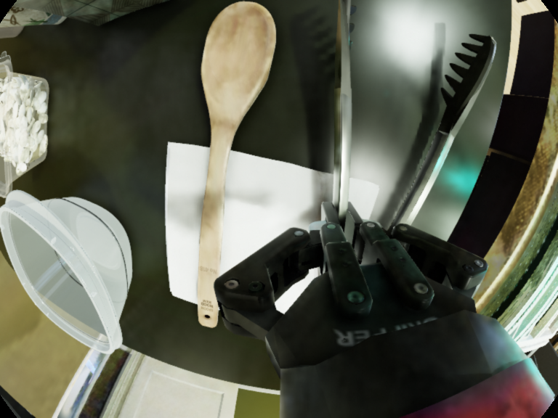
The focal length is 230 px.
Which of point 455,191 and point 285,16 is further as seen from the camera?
point 455,191

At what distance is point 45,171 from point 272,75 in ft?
0.916

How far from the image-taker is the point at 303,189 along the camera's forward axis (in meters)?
0.170

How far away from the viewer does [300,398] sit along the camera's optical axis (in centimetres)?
4.1

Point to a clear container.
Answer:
[24,151]

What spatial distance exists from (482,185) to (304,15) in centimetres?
27.5

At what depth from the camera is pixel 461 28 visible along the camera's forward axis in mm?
107

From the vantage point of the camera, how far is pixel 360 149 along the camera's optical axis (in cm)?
15.8

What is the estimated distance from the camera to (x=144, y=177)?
172 millimetres

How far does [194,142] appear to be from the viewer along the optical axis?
0.526 ft

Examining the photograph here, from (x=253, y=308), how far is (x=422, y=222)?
0.565 ft

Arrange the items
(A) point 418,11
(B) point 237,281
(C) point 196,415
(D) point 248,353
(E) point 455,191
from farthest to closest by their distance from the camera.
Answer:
(C) point 196,415
(D) point 248,353
(E) point 455,191
(A) point 418,11
(B) point 237,281

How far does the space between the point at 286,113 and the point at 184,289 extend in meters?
0.196

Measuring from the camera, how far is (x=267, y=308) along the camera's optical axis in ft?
0.265

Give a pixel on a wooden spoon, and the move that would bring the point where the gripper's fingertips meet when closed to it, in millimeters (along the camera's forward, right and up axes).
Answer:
(228, 59), offset (-40, -75, 103)

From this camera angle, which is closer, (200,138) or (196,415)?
(200,138)

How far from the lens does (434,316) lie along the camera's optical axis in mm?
62

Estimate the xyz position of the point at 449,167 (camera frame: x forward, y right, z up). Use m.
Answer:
(0.158, 0.146, 0.036)

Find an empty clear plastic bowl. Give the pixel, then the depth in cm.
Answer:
(74, 292), 18.9 cm

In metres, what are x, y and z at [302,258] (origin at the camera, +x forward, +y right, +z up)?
(0.118, 0.012, -0.026)
